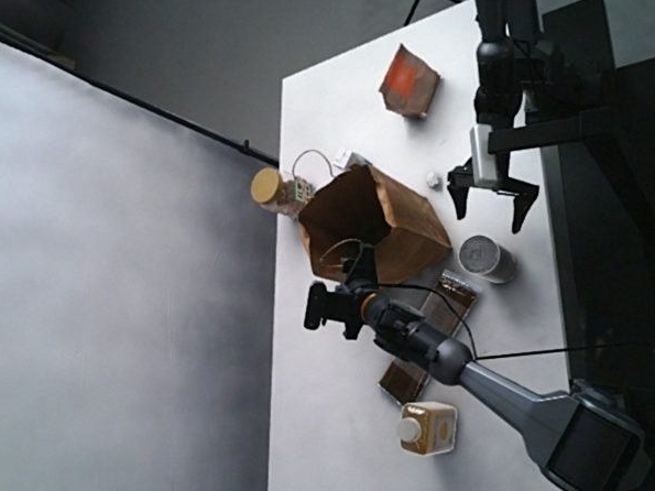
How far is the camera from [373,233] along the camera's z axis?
127.6 cm

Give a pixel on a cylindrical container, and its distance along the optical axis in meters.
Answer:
[486,263], 0.976 meters

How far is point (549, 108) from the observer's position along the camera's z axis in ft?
3.492

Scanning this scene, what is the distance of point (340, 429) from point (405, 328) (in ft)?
1.995

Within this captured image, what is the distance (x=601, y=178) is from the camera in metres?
1.035

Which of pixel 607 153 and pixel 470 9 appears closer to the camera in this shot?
pixel 607 153

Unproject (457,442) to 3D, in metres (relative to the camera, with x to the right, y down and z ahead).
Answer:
(0.253, 0.385, 1.068)

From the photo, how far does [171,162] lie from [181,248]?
0.854 feet

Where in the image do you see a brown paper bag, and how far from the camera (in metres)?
[340, 232], 1.239 metres

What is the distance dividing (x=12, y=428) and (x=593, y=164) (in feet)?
4.254

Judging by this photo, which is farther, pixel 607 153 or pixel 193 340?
pixel 193 340

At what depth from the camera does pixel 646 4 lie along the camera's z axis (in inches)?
68.47

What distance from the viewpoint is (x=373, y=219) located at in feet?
4.042

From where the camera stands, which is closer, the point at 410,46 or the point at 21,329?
the point at 21,329

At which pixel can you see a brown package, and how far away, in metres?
(396, 89), 1.178 metres

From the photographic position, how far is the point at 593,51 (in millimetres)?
1090

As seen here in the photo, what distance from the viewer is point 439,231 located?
113.6 centimetres

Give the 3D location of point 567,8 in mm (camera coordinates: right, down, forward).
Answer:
(517, -513, 1139)

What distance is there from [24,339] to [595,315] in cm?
116.6

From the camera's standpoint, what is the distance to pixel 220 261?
1.651 m
